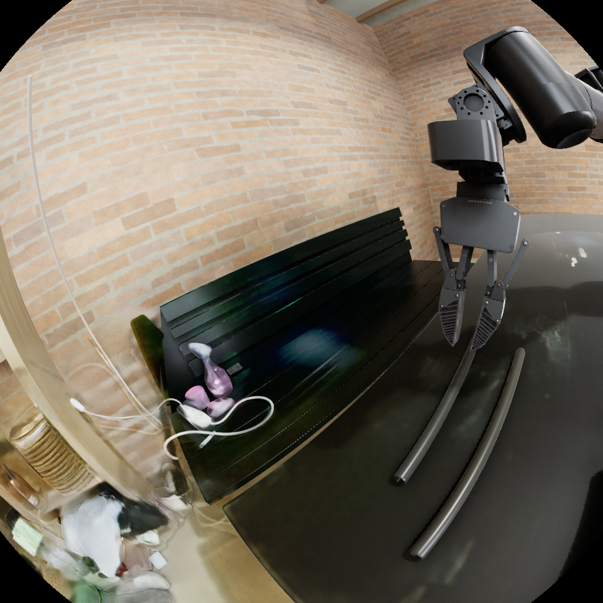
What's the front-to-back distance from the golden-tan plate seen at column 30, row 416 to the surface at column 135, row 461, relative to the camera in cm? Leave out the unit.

33.2

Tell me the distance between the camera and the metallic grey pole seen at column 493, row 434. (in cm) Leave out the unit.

16.8

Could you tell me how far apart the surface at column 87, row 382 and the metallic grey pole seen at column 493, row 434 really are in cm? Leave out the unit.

114.4

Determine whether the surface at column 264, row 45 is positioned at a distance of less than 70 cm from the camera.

No.

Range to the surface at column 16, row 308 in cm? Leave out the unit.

47.3

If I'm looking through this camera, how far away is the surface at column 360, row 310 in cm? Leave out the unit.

119.5

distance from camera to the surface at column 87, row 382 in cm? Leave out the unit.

72.2

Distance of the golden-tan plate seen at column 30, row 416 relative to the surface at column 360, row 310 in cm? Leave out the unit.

148.0

